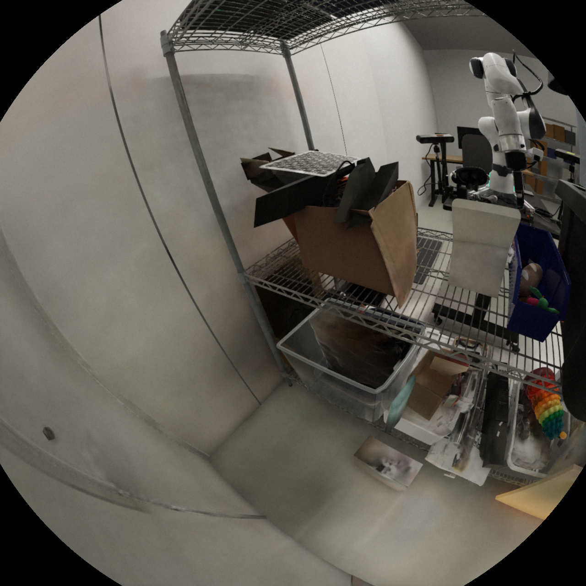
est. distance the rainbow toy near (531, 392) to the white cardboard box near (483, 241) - 0.70 meters
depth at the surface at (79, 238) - 0.41 meters
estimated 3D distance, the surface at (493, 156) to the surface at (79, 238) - 1.66 meters
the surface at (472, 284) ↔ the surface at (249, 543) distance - 0.88 meters
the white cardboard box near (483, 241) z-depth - 0.37 meters
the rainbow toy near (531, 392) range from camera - 0.49 meters
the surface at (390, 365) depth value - 0.58 meters
